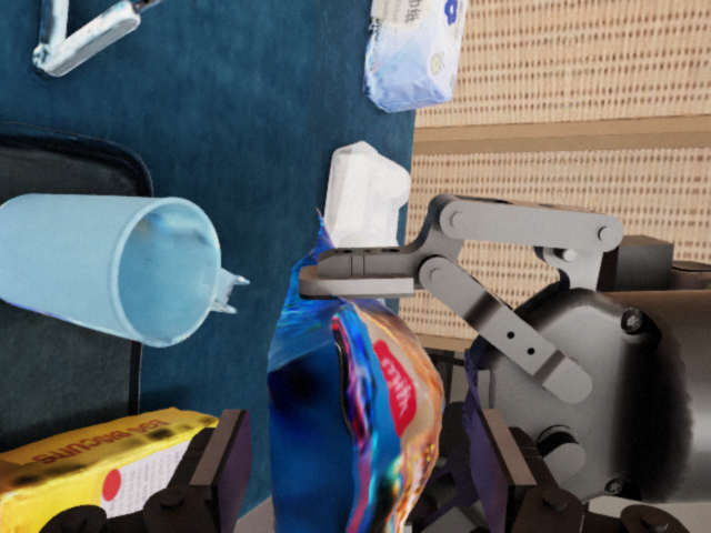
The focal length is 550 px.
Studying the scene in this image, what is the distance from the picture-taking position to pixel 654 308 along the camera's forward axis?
18.4cm

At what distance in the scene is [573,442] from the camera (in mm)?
184

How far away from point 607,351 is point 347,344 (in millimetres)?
114

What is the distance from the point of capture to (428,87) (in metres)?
0.679

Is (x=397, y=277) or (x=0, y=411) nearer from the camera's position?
(x=397, y=277)

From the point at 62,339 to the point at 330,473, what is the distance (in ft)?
0.883

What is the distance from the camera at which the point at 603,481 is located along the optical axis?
0.197 metres

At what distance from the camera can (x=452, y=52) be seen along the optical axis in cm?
71.3

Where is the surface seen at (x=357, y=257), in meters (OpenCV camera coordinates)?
(0.001, -0.003, 0.180)

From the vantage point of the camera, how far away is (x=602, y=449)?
7.65 inches

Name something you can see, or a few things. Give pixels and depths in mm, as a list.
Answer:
- light blue tissue pack (399,34): 674 mm
- light blue cup (161,294): 319 mm
- wire rack (79,49): 301 mm

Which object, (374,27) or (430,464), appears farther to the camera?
(374,27)

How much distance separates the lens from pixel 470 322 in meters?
0.178

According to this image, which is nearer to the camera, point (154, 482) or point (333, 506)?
point (333, 506)

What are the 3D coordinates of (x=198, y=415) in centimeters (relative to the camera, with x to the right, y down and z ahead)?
(-11.7, 11.2, 41.1)

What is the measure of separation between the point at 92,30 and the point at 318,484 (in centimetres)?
27.4

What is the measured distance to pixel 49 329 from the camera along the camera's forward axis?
331 mm

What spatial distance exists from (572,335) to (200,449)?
4.83 inches
